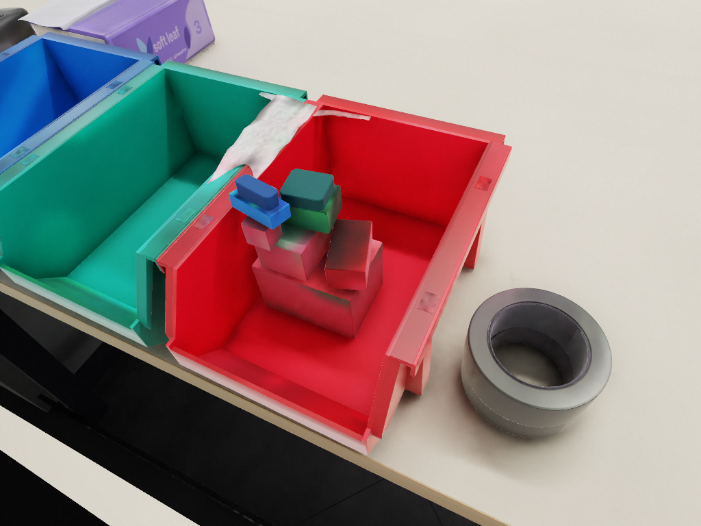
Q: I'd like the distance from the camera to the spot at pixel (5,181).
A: ~25.1cm
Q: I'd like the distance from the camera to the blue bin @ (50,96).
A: ~37.7cm
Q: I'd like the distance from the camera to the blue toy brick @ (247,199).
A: ~21.2cm
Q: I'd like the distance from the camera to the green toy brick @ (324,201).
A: ~21.4cm
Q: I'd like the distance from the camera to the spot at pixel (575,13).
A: ~48.6cm
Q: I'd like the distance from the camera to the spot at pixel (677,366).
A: ~24.0cm
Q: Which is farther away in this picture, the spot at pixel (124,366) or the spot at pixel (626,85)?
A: the spot at pixel (124,366)
